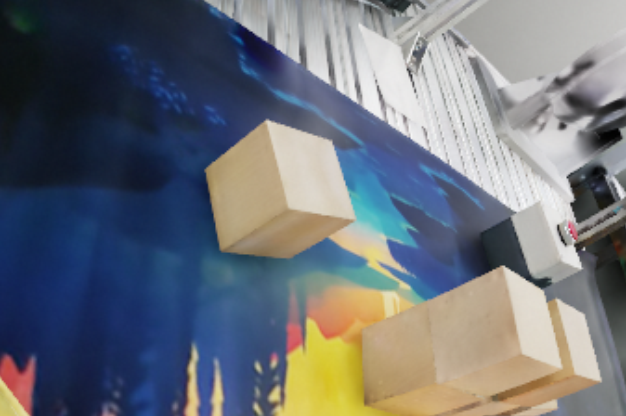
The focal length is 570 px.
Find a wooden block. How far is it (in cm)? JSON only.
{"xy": [259, 182], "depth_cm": 31.7}
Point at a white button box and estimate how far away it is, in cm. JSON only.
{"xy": [541, 227], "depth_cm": 53.8}
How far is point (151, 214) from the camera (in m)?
0.311
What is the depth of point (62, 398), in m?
0.220
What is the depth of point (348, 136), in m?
0.507
